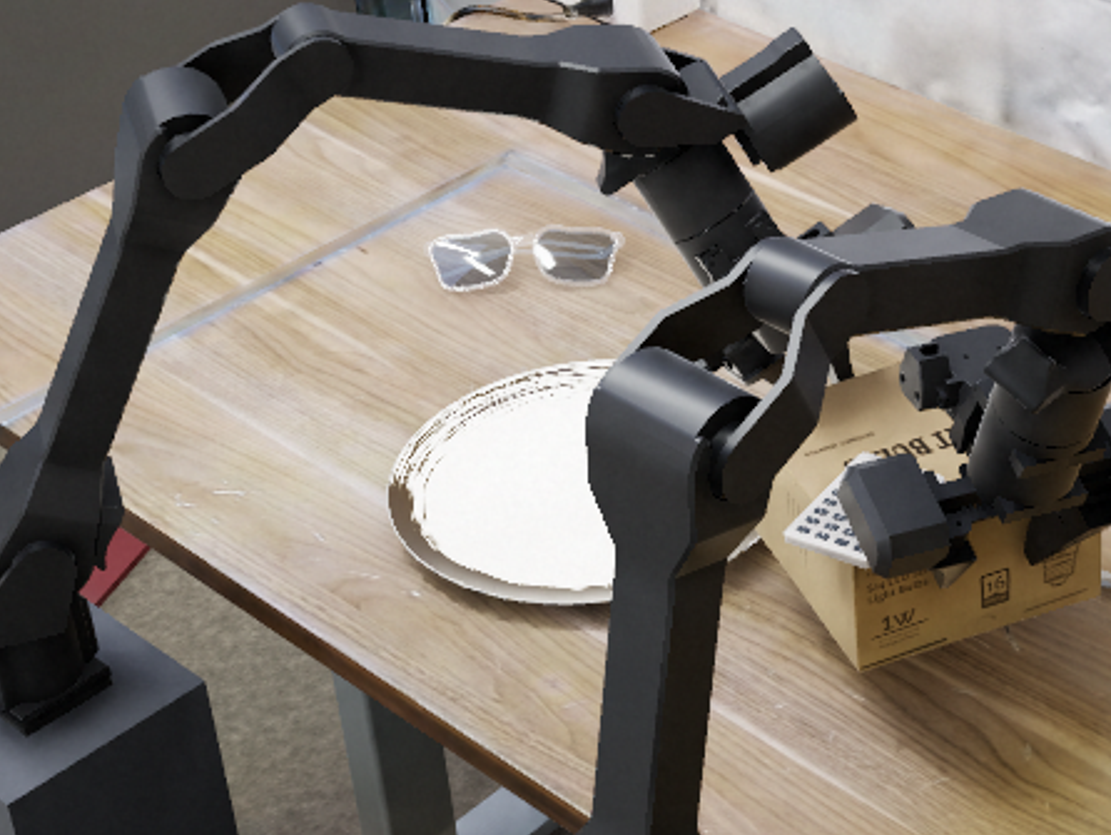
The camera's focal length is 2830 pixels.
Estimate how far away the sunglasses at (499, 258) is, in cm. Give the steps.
Physical span ≈ 13.2 cm
Opposite edges: (431, 261), (614, 253)
Apparent span = √((614 − 431)² + (261 − 253)²) = 183 px
Distance = focal length × physical span ÷ apparent span = 2830 × 13.2 ÷ 183 = 204.1 cm
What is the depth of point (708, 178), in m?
1.628
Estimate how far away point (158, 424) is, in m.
1.917
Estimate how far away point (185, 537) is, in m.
1.809
